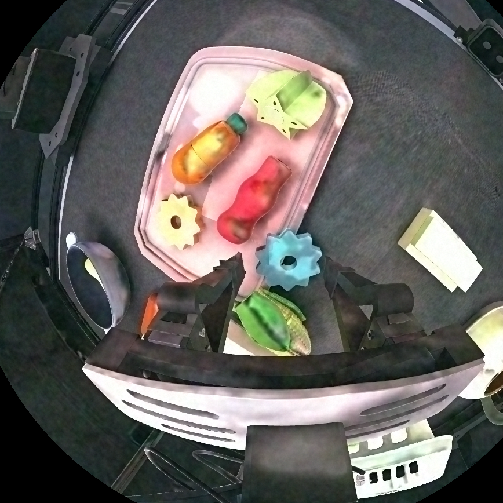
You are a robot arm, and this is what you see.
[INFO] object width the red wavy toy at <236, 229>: 0.026 m
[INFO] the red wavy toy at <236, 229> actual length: 0.068 m
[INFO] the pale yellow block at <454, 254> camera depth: 0.116 m
